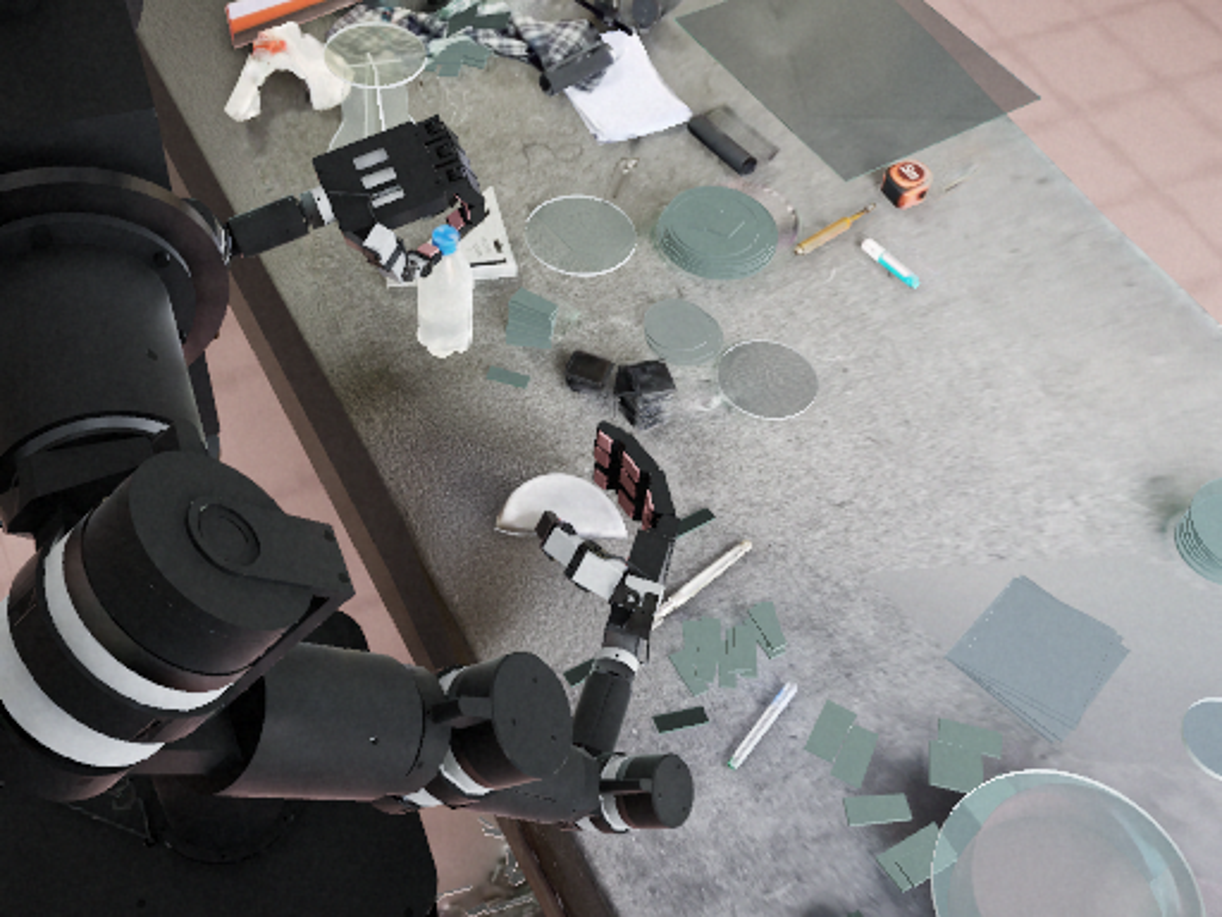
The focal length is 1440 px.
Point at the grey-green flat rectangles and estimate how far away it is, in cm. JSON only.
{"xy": [855, 758], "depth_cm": 171.0}
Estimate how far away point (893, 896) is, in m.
1.62
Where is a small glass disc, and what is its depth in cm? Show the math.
Location: (681, 316)
Edges: (644, 324), (710, 324)
Apparent size = 710 - 644 = 66 px
Physical size ≈ 9.7 cm
Depth = focal length · physical size / apparent size = 1440 · 9.7 / 66 = 211.6 cm
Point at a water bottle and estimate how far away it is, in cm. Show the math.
Location: (442, 330)
Edges: (418, 303), (471, 303)
Apparent size = 471 - 418 = 53 px
Physical size ≈ 7.0 cm
Depth = focal length · physical size / apparent size = 1440 · 7.0 / 53 = 190.2 cm
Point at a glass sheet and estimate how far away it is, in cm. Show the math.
Location: (1058, 634)
Edges: (986, 619), (1097, 677)
Apparent size = √((1097 - 986)² + (677 - 619)²) = 125 px
Physical size ≈ 15.1 cm
Depth = focal length · physical size / apparent size = 1440 · 15.1 / 125 = 174.0 cm
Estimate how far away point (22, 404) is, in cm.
84.8
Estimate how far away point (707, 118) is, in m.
2.41
